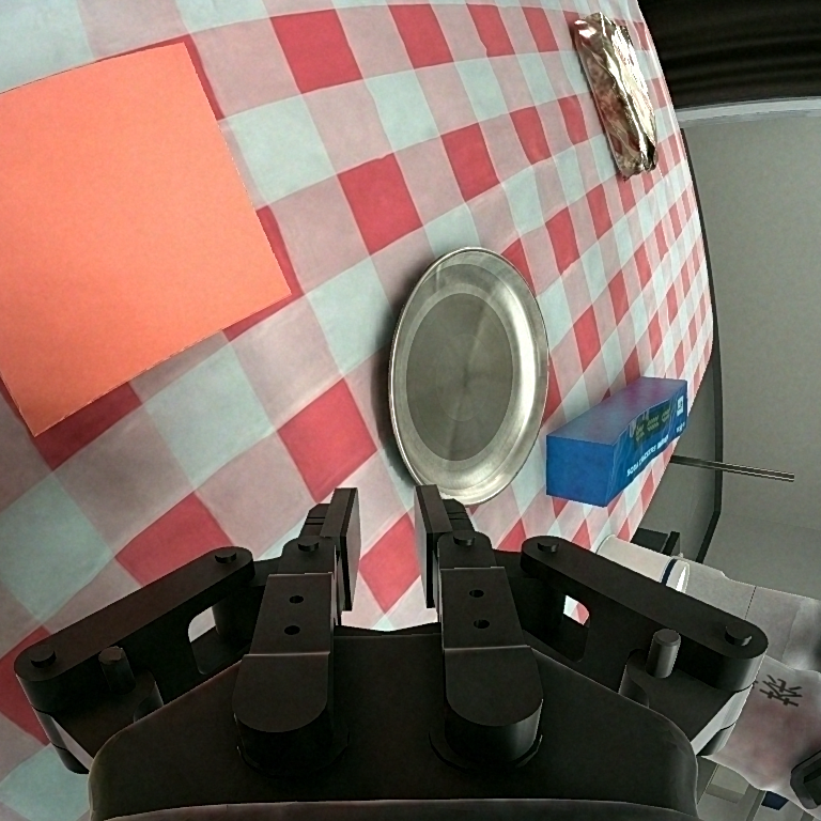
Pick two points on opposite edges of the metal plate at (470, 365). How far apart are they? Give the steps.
Actual size ≈ 14.0 cm
Edges: (468, 245), (468, 507)
Size in pixels = 507 - 245 = 262 px
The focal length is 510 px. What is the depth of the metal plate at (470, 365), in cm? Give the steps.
Distance = focal length · actual size / size in pixels = 510 · 14.0 / 262 = 27.3 cm
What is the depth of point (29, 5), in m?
0.105
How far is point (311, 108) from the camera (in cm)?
19.3
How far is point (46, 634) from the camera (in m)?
0.141
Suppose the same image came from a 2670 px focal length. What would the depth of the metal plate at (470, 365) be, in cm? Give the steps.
Distance = focal length · actual size / size in pixels = 2670 · 14.0 / 262 = 142.7 cm
